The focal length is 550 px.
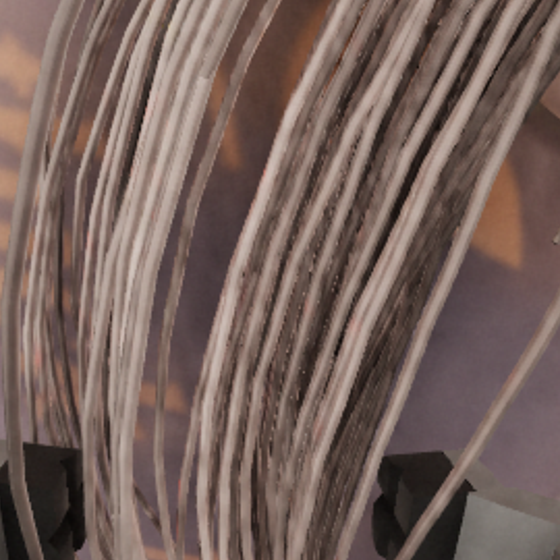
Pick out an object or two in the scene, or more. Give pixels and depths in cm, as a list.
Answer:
- wire coil [353,185]: 6.3 cm

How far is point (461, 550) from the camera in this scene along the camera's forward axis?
7.1cm

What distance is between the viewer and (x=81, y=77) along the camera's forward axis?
6.6 centimetres

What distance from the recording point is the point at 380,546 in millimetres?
83

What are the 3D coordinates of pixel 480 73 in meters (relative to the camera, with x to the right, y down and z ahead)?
(0.019, -0.019, 0.048)

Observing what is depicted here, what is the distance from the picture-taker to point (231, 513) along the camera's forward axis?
0.301ft

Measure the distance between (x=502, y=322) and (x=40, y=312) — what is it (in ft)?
0.327

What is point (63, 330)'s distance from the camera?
0.090m

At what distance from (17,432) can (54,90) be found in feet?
0.098

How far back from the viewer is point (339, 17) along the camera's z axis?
60mm

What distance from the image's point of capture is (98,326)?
60 millimetres

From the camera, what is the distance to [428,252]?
7.6cm

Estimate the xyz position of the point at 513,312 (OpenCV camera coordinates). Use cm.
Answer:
(5.5, 0.8, 12.3)
